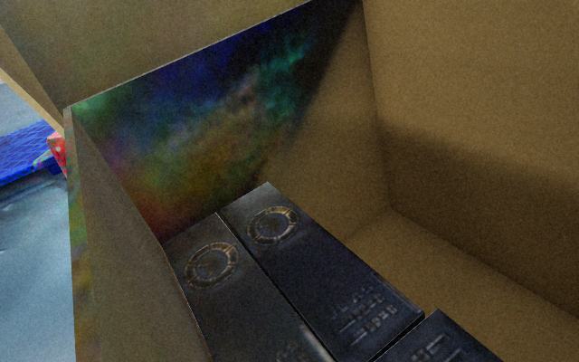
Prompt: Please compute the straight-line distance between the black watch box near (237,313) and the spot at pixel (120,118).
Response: About 131 mm apart.

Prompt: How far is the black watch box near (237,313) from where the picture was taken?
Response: I'd say 182 mm.

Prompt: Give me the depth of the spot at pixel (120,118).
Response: Roughly 205 mm.

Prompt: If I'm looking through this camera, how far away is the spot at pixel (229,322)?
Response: Roughly 179 mm.

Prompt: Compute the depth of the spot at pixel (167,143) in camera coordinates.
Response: It's roughly 226 mm from the lens.

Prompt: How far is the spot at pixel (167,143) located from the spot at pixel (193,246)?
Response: Just about 71 mm.

